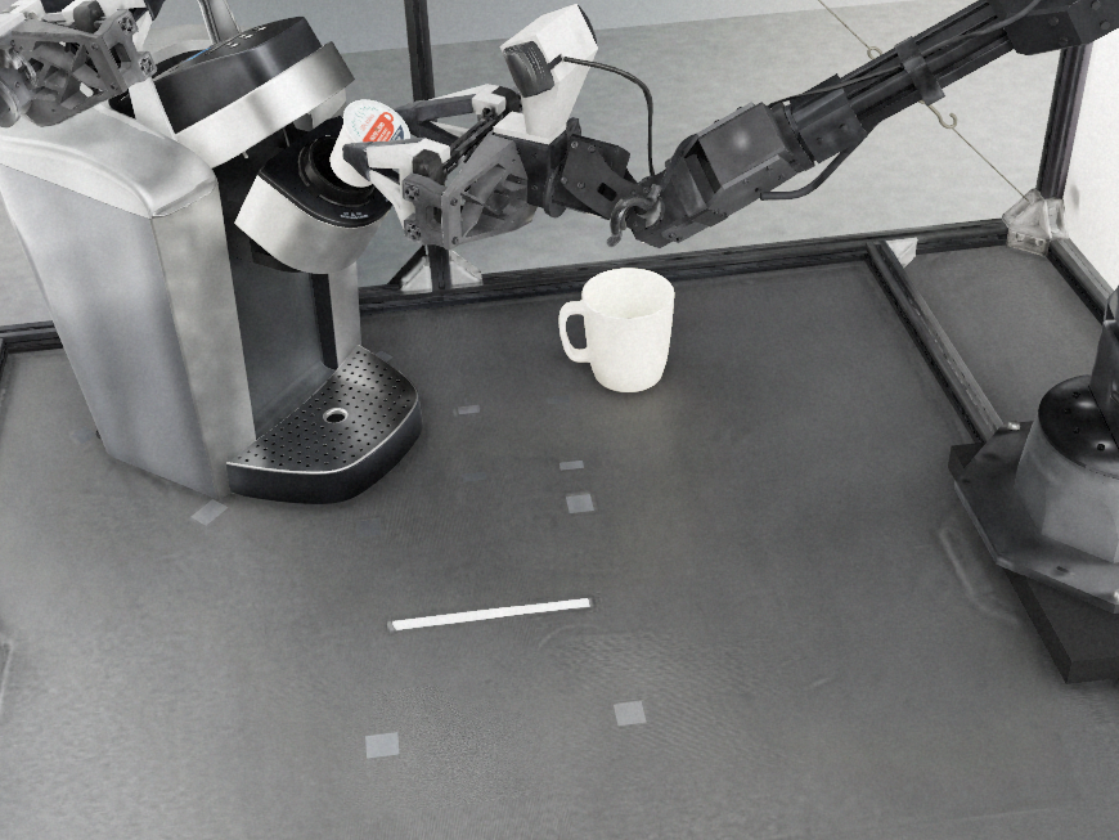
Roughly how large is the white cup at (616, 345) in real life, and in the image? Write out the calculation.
True span ≈ 10.8 cm
Endpoints: (616, 269), (616, 390)
Span in the image = 390 − 269 = 121 px
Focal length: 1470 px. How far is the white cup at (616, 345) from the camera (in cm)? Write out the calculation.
Depth = focal length × true span ÷ span in the image = 1470 × 10.8 ÷ 121 = 131.2 cm
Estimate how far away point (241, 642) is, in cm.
108.2
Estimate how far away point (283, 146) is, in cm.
117.1
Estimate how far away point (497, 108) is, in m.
1.010
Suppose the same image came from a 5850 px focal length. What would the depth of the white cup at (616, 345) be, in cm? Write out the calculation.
Depth = focal length × true span ÷ span in the image = 5850 × 10.8 ÷ 121 = 522.1 cm
